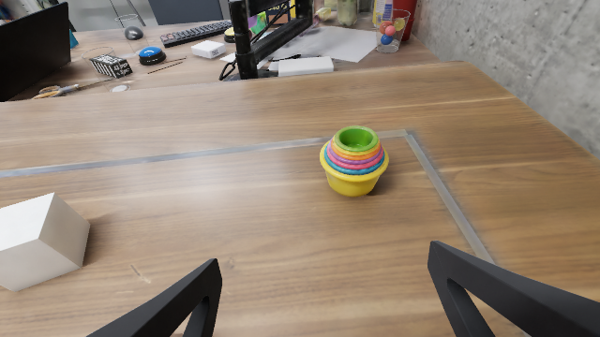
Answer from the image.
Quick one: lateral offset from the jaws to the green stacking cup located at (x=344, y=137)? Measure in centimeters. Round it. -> Best guess: 5 cm to the right.
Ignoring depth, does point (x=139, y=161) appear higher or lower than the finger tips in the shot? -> In the shot, point (x=139, y=161) appears higher than the finger tips.
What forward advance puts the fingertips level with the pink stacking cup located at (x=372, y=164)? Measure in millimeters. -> About 197 mm.
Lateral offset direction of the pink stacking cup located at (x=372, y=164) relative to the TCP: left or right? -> It's right for the pink stacking cup located at (x=372, y=164).
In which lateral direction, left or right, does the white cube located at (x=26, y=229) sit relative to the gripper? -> Looks like left.
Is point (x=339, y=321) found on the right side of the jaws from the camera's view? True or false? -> True
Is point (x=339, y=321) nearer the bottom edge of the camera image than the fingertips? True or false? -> True.
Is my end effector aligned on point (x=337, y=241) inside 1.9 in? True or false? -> False
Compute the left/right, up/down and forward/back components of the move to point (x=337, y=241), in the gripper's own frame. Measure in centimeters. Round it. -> In the end effector's own frame, reaching point (x=337, y=241) takes a move of 3 cm to the right, 11 cm down and 16 cm forward.
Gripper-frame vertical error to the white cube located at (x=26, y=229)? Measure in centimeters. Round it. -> The up/down move of the end effector in its own frame that lines it up with the white cube located at (x=26, y=229) is 8 cm down.
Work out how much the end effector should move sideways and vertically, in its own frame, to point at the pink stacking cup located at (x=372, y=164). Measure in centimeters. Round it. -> The sideways and vertical offset from the gripper's axis to the pink stacking cup located at (x=372, y=164) is 8 cm to the right and 3 cm down.
